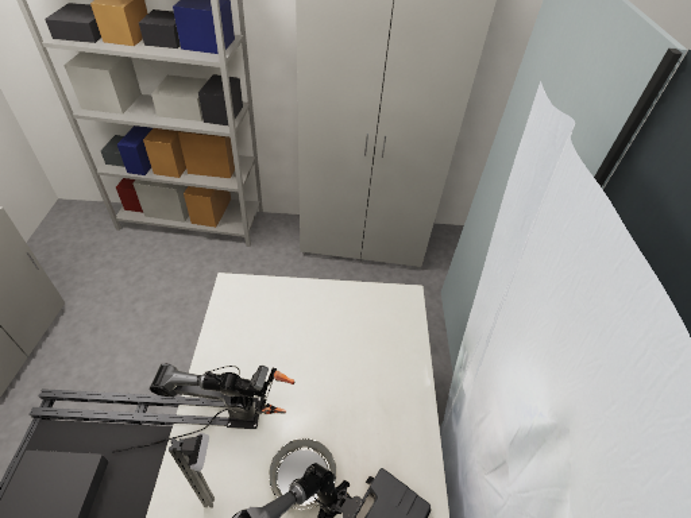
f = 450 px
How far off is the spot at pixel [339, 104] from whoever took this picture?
240 centimetres
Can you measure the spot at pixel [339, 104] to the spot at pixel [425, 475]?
182 centimetres
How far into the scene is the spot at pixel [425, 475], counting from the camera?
160 centimetres
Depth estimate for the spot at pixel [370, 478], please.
156 centimetres
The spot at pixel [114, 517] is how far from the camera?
146 centimetres
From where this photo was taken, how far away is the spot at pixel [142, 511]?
147 centimetres
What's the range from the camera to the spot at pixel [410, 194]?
279 centimetres
